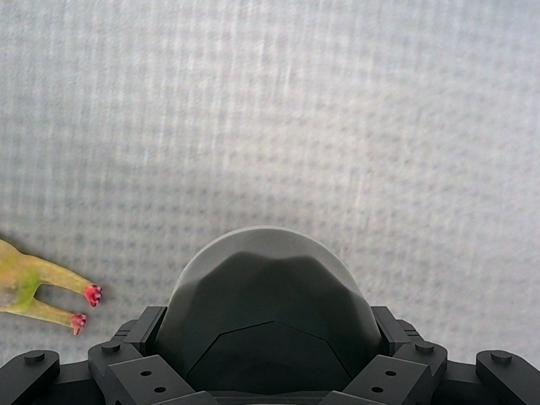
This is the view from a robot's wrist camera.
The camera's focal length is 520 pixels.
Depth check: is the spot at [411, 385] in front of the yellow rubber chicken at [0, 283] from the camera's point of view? yes
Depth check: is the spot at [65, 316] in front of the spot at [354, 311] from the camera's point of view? no
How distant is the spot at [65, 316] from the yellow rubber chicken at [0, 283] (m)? 0.044 meters
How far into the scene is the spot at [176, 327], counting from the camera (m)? 0.146 meters
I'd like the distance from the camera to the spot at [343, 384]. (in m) 0.138 meters
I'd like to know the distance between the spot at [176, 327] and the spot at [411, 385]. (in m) 0.067 meters
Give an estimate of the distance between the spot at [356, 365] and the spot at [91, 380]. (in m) 0.070 meters
